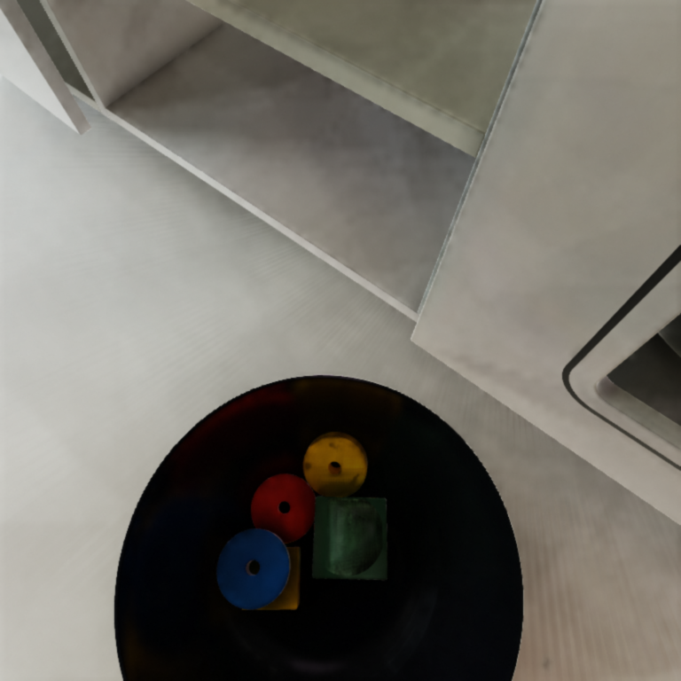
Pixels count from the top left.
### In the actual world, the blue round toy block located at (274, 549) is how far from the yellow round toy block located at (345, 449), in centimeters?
approx 6.2 centimeters

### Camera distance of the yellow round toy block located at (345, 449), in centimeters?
Close to 24.8 centimeters.

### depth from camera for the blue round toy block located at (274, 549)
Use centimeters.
About 22.7 centimeters from the camera.

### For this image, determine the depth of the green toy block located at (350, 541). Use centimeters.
Approximately 22.4 centimeters.

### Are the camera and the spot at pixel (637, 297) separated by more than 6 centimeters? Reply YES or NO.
YES.

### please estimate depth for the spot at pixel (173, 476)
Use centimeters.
The depth is 21.7 centimeters.

